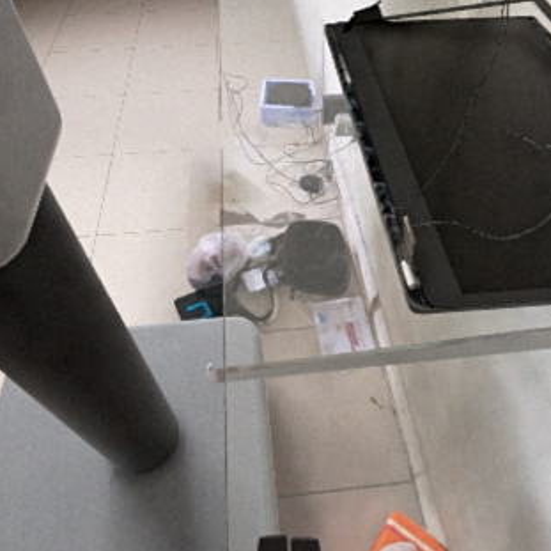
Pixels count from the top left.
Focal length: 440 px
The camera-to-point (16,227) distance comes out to 27.4 centimeters.
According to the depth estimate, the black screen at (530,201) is 28.2 centimeters from the camera.
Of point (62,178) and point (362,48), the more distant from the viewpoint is point (62,178).
